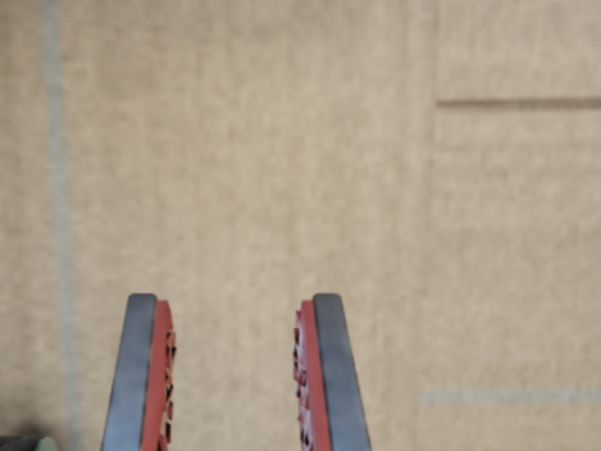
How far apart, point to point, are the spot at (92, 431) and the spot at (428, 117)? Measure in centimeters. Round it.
Approximately 50 cm.
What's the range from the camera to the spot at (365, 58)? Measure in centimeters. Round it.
Approximately 68 cm.
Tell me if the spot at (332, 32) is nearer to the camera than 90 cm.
Yes.
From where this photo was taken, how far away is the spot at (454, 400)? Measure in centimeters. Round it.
Approximately 77 cm.
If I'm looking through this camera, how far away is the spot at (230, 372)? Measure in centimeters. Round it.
Approximately 73 cm.
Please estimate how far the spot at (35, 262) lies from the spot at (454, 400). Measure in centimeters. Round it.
Approximately 49 cm.
